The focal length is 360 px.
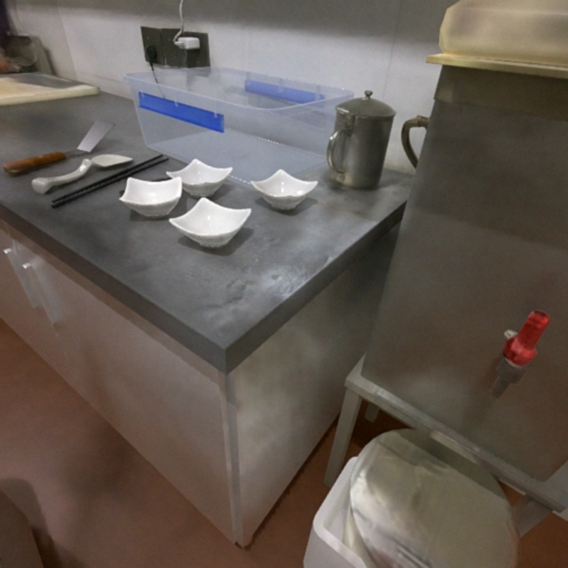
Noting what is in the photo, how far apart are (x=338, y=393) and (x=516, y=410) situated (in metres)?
0.456

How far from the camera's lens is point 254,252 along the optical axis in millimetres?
485

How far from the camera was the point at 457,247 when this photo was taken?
478 mm

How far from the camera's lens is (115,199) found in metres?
0.592

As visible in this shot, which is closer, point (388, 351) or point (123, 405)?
point (388, 351)

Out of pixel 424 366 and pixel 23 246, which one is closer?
pixel 424 366

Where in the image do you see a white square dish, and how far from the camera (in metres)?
(223,223), 0.513 metres

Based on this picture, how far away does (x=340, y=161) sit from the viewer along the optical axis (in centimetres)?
65.3

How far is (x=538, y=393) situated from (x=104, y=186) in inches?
29.43

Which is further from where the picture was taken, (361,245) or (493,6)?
(361,245)

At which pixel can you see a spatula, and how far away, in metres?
(32, 162), 0.660 metres

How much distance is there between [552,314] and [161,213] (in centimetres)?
54.1

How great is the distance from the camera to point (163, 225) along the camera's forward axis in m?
0.530

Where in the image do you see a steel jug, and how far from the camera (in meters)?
(349, 142), 0.626 meters

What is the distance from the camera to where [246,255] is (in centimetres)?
47.9

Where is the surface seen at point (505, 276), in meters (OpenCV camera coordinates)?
(0.281, -0.010, 0.458)

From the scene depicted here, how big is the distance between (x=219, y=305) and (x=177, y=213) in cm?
23.5

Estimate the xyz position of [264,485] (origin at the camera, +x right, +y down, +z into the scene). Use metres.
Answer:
(-0.039, 0.397, 0.710)

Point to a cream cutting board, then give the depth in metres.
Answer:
(30,85), 1.181 metres

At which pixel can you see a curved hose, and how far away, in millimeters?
(414, 159), 652 millimeters

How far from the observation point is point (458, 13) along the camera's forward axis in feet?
1.050

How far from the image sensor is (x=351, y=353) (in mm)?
865
